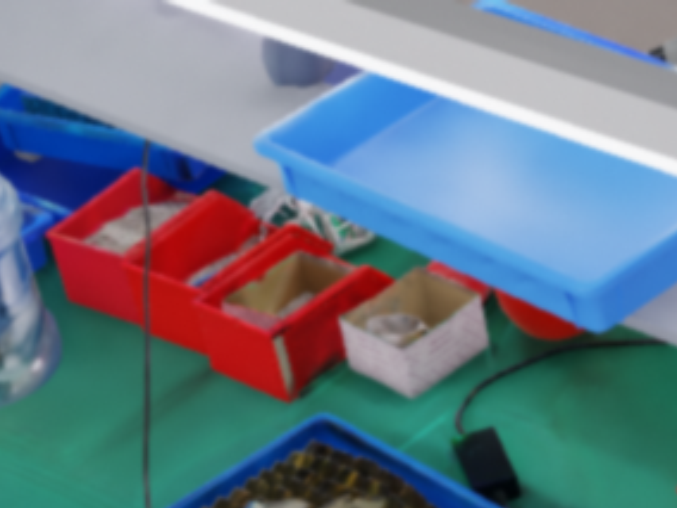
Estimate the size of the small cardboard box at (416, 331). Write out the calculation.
True size ~ 19.4 cm
Edges: (355, 372), (476, 292)
Size in pixels = sqrt((476 - 355)**2 + (372 - 292)**2) = 145 px
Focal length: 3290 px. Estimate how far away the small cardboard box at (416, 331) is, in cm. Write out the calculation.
Depth = focal length * true size / size in pixels = 3290 * 19.4 / 145 = 440.2 cm
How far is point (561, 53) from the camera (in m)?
2.837
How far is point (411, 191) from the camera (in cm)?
377.0
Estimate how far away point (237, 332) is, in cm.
431.6
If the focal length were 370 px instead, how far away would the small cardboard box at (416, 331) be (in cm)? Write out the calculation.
Depth = focal length * true size / size in pixels = 370 * 19.4 / 145 = 49.5 cm
